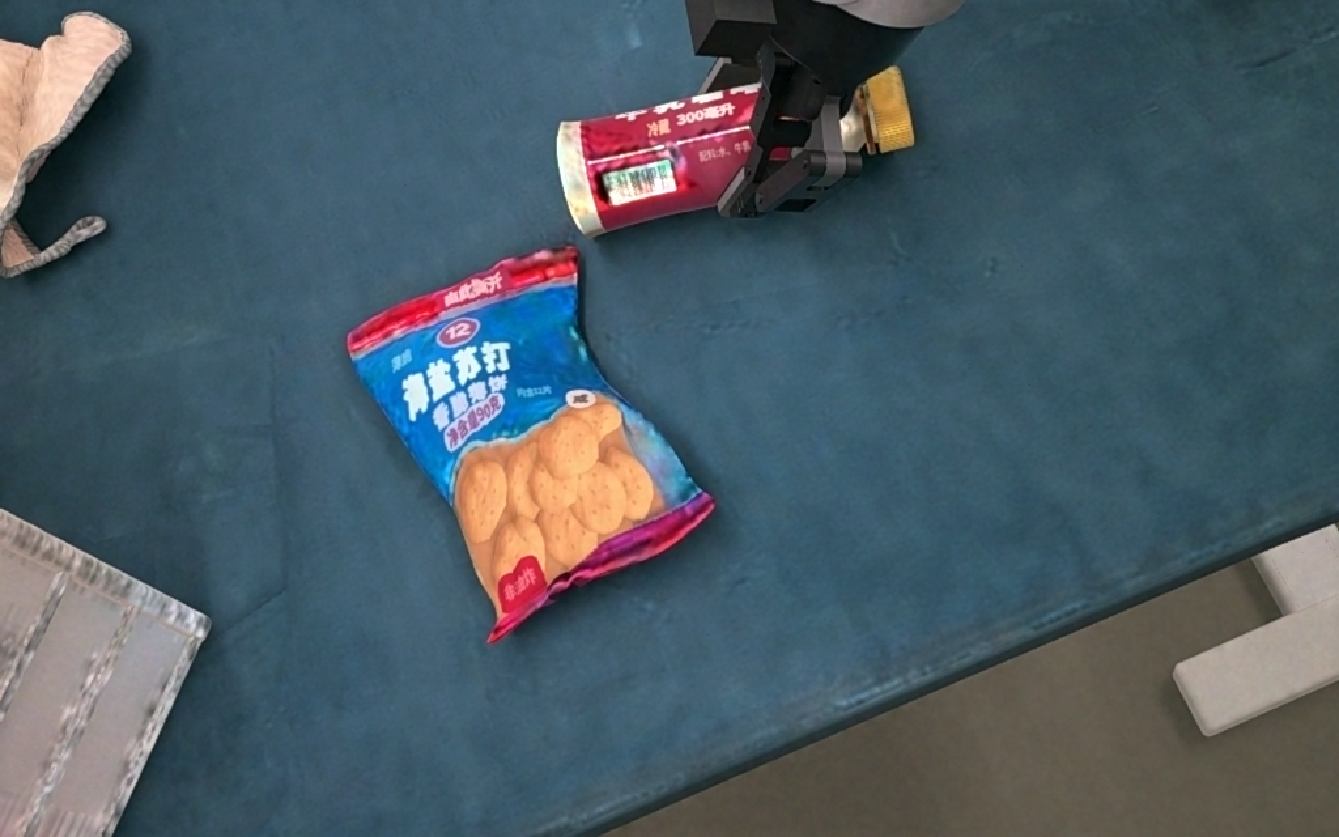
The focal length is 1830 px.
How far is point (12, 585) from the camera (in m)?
0.73
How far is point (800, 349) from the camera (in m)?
0.87
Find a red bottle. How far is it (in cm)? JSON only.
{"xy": [599, 192], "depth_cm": 86.4}
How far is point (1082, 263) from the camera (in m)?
0.86
